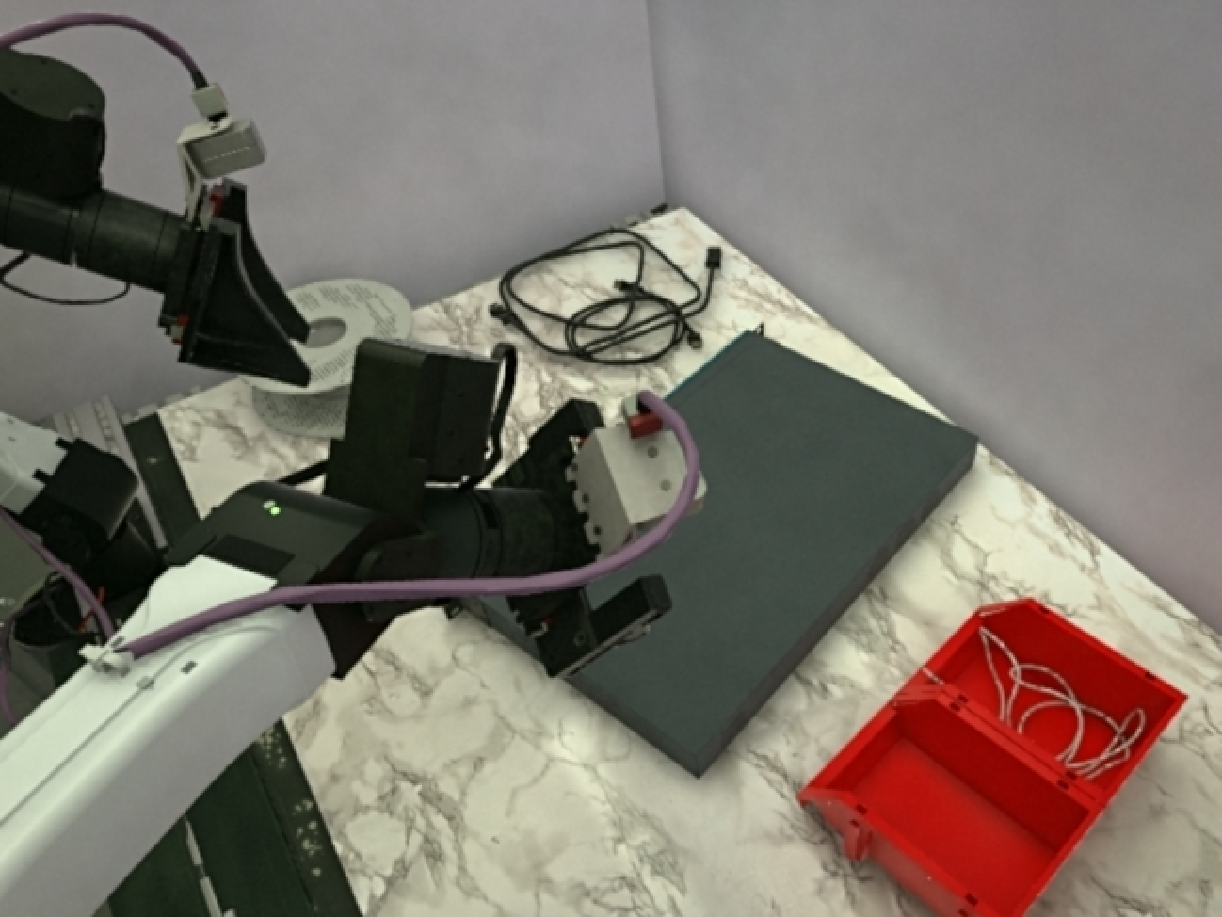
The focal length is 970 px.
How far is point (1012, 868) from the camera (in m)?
0.72
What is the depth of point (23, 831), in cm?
30.2
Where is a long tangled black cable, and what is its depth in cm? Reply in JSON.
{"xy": [712, 251], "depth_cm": 124.3}
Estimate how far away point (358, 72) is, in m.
1.05
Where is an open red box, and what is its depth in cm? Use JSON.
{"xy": [993, 823], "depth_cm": 74.7}
